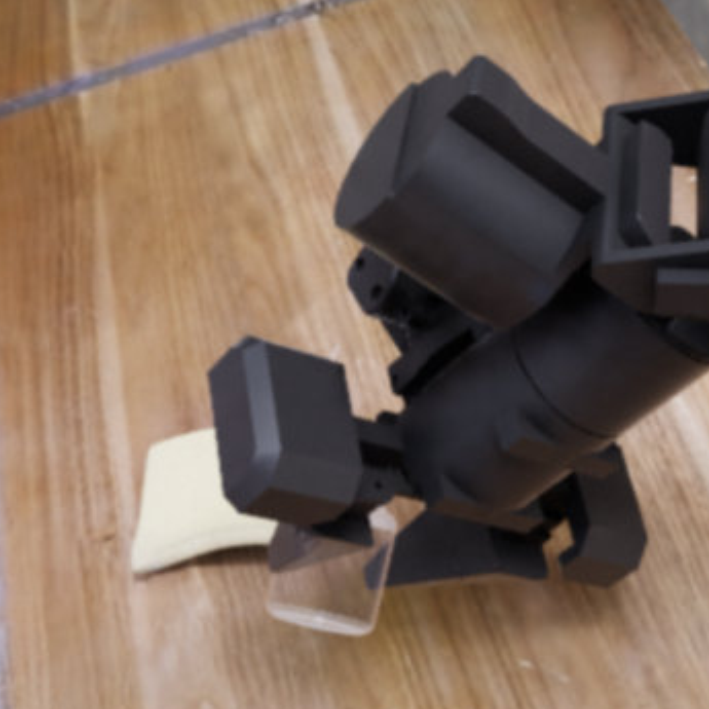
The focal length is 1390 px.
<question>From this vantage point, how far off is the point at (227,83)? [centimetres] Answer in JSON.</question>
<answer>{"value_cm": 98.9}</answer>
<question>closest to cam between the point at (379,650) and the point at (545,38)? Answer in JSON.</question>
<answer>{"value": "point at (379,650)"}</answer>
<question>I need to know if the point at (292,677) is closer than 28 cm to the camera. Answer in JSON.</question>
<answer>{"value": false}</answer>
<question>Report the depth value at the point at (397,153). [centimetres] Answer in JSON.</question>
<answer>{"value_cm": 41.4}</answer>
<question>From the camera, how far is the point at (539,7)? [centimetres] Answer in JSON.</question>
<answer>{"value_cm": 96.0}</answer>
<question>i need the depth for the point at (165,97)
[centimetres] Answer in JSON.</question>
<answer>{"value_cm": 99.6}</answer>
